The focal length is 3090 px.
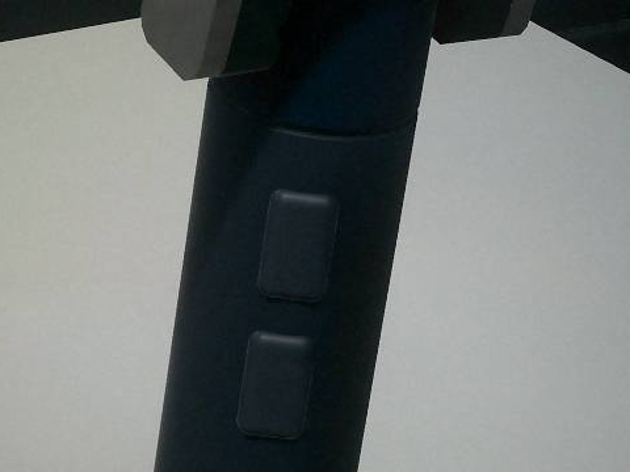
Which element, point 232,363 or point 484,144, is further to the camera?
point 484,144

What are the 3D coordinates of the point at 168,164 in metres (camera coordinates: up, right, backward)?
(0.028, -0.057, -1.212)

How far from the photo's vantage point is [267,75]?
1.562 feet

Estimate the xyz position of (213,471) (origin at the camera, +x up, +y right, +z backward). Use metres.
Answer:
(-0.038, -0.017, -0.505)

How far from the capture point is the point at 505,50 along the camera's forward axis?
1354 mm

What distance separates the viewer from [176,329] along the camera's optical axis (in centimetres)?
50.7

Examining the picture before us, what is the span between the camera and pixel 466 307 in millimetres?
1120

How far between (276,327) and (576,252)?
0.687 meters

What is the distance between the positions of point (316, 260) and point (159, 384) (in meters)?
0.565

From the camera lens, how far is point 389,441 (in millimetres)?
1024

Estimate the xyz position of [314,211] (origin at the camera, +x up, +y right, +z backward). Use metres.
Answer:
(0.004, 0.000, -0.482)

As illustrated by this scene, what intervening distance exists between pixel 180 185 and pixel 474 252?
11.9cm

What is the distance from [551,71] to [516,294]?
8.86 inches

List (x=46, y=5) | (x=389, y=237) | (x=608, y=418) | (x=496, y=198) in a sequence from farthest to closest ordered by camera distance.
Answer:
1. (x=46, y=5)
2. (x=496, y=198)
3. (x=608, y=418)
4. (x=389, y=237)

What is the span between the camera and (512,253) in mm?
1165

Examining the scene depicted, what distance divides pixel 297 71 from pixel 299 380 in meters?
0.053

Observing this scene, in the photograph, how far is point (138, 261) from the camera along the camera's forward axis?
1131 millimetres

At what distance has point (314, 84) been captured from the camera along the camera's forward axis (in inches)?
18.67

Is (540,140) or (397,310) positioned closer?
(397,310)

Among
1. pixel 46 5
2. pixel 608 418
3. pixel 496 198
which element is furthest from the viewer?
pixel 46 5

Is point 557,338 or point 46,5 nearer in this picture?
point 557,338

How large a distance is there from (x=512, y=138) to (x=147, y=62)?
0.160 metres

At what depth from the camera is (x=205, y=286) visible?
0.496 metres
